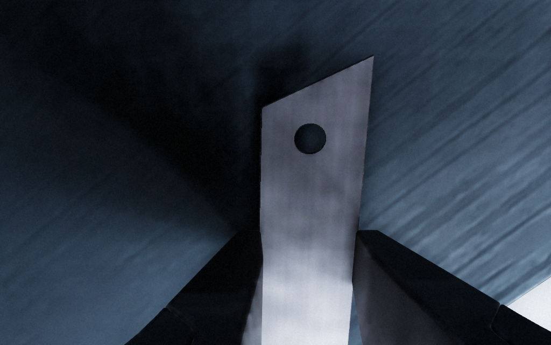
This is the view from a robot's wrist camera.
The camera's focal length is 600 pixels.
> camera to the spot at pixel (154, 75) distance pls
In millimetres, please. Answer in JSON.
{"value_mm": 104}
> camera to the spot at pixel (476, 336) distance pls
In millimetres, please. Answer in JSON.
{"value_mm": 69}
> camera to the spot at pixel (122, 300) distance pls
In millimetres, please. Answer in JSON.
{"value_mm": 121}
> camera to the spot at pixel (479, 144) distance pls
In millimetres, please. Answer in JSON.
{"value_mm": 113}
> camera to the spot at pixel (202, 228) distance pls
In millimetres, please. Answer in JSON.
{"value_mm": 116}
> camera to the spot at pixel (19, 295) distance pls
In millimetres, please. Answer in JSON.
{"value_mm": 119}
